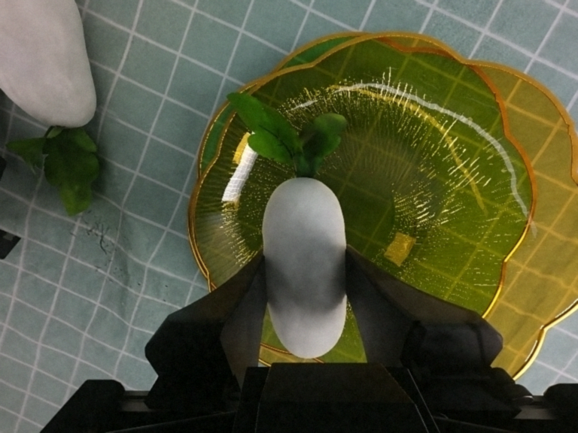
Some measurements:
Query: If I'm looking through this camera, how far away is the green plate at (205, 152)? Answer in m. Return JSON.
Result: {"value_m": 0.126}
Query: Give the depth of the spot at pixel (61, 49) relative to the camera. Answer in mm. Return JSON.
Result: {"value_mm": 127}
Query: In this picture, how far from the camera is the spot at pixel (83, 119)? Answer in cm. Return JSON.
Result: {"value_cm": 14.7}
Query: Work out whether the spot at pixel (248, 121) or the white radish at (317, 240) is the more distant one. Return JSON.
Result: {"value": "spot at pixel (248, 121)"}
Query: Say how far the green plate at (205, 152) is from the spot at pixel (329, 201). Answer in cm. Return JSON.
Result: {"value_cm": 9.9}
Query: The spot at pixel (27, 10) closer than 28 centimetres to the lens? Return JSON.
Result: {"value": true}
